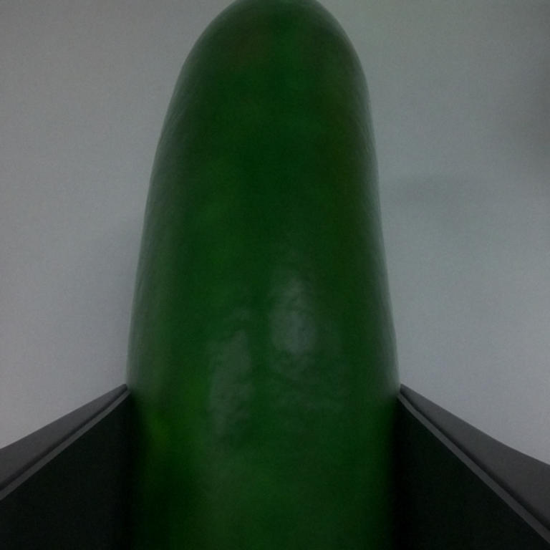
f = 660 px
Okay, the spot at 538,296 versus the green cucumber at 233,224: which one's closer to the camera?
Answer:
the green cucumber at 233,224
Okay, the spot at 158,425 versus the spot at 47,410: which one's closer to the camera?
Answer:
the spot at 158,425
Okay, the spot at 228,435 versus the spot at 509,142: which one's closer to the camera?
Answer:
the spot at 228,435
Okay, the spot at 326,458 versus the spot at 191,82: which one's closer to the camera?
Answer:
the spot at 326,458
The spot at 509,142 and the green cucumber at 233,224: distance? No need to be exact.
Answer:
14 centimetres
